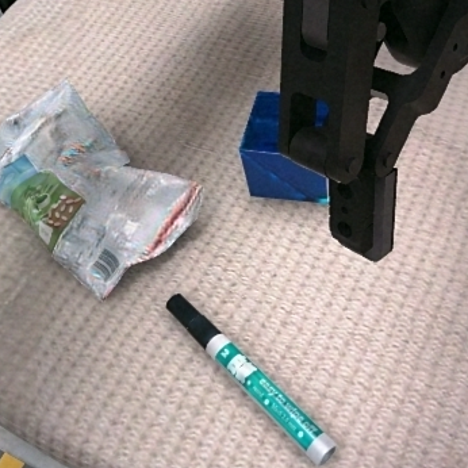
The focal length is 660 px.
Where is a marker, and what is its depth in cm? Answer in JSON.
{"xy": [268, 396], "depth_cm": 40.2}
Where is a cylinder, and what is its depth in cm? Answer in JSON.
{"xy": [195, 322], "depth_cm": 43.8}
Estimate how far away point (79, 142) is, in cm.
53.2
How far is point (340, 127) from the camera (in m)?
0.18
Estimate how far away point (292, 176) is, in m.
0.48
